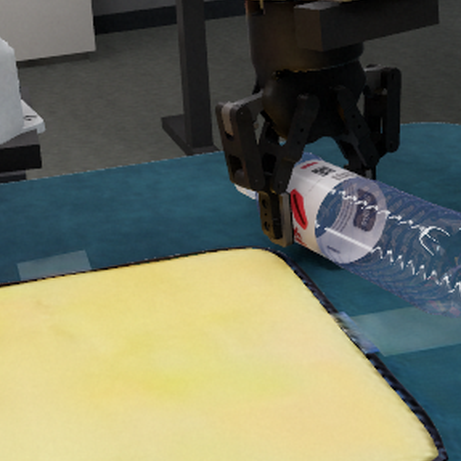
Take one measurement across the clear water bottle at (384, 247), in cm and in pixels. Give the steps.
Real size ≈ 6.0 cm
Opposite edges: (371, 282), (407, 192)
Size in pixels = √((407 − 371)² + (282 − 192)²) = 97 px
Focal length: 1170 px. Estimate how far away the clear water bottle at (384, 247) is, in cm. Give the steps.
Depth = focal length × real size / size in pixels = 1170 × 6.0 / 97 = 72.4 cm
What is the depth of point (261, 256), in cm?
80.7
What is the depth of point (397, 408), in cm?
60.7
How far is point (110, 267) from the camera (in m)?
0.813
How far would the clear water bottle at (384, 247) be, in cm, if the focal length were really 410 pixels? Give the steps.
Depth = focal length × real size / size in pixels = 410 × 6.0 / 97 = 25.4 cm
